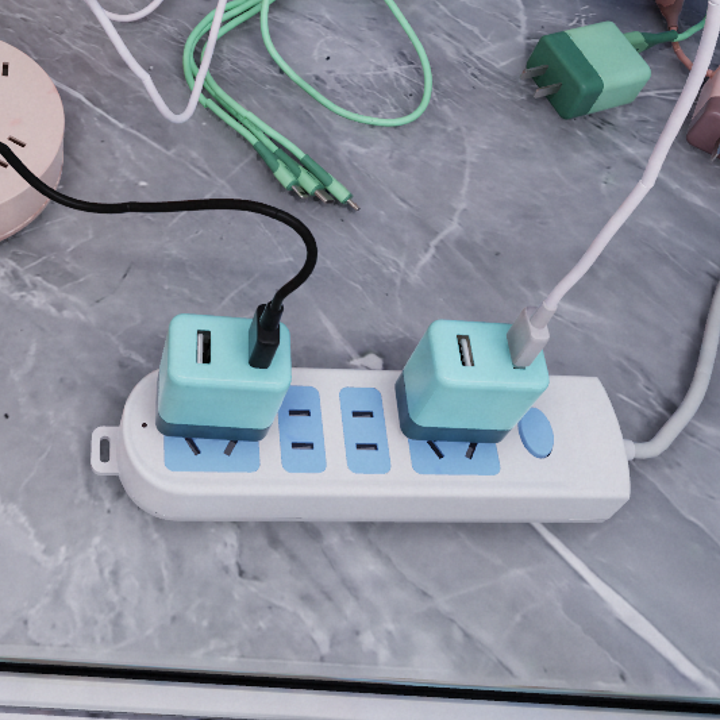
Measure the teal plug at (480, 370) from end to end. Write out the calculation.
True span ≈ 5.1 cm
Endpoints: (402, 370), (547, 370)
Span in the image = 547 − 402 = 145 px
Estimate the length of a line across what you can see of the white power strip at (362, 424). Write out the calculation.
True span ≈ 5.5 cm
Endpoints: (362, 521), (363, 370)
Span in the image = √((363 − 362)² + (521 − 370)²) = 151 px
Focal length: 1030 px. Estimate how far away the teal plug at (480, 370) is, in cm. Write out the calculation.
Depth = focal length × true span / span in the image = 1030 × 5.1 / 145 = 36.2 cm
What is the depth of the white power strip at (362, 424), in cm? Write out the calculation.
Depth = focal length × true span / span in the image = 1030 × 5.5 / 151 = 37.5 cm
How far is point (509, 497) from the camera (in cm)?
37.2
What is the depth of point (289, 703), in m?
0.352
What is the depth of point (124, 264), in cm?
43.4
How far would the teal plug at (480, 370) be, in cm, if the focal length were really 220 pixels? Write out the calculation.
Depth = focal length × true span / span in the image = 220 × 5.1 / 145 = 7.7 cm
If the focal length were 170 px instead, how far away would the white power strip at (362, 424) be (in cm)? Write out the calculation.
Depth = focal length × true span / span in the image = 170 × 5.5 / 151 = 6.2 cm
